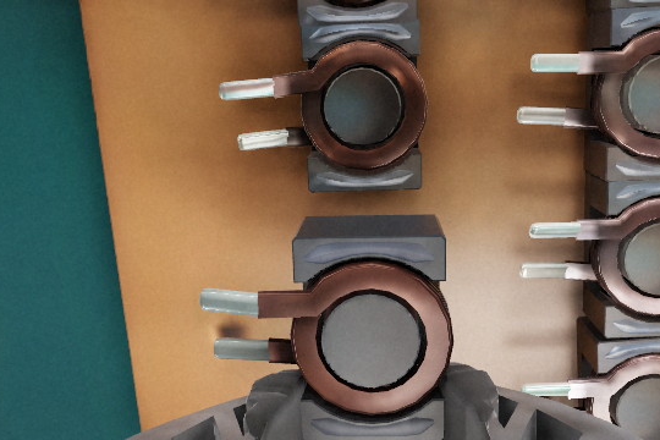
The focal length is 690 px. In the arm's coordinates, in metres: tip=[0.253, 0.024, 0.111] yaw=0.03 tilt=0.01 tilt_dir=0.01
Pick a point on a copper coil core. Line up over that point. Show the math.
Copper coil core: at (642, 235)
Spot straight below the gripper: (374, 321)
Offset right in the image ≈ 0.054 m
Offset up in the image ≈ 0.022 m
Image right, in the arm's axes = (cos(yaw), sin(yaw)) = (cos(0.03), sin(0.03)) = (1.000, 0.030)
Image up, in the arm's axes = (-sin(yaw), cos(yaw)) = (-0.030, 1.000)
Move = offset right · image right + offset up · image up = 0.054 · (1.000, 0.030) + 0.022 · (-0.030, 1.000) = (0.053, 0.024) m
Goal = tip + move = (0.253, 0.024) + (0.053, 0.024) = (0.306, 0.048) m
Length of the move = √(0.053² + 0.024²) = 0.058 m
Lined up already (within 0.02 m)? 0.058 ≥ 0.02, so no
